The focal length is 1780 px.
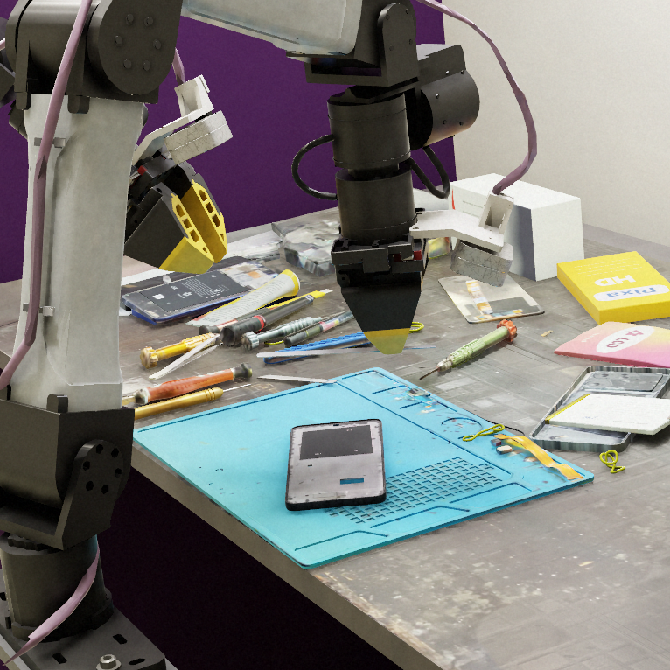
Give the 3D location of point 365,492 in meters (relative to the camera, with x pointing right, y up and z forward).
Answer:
(0.022, -0.115, 1.301)

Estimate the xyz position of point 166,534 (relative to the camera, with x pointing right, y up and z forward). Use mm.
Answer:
(-208, -247, 2201)

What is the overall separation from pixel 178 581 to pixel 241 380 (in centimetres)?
68.3

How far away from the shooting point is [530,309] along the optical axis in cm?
171.4

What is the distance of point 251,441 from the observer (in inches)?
56.94

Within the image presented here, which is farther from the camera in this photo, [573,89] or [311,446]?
[573,89]

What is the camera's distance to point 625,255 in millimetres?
1810

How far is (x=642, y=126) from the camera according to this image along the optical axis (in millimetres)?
1917

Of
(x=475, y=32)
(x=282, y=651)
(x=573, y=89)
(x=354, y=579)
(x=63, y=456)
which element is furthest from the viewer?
(x=282, y=651)

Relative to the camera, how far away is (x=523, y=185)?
1.890 metres

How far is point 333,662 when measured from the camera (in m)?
2.362

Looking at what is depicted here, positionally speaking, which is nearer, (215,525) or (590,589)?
(590,589)

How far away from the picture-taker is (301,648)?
7.653 feet

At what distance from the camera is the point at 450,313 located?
68.40 inches

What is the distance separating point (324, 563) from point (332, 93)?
3.506 feet

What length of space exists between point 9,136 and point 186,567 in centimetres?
59.1

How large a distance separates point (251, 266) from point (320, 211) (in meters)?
0.230
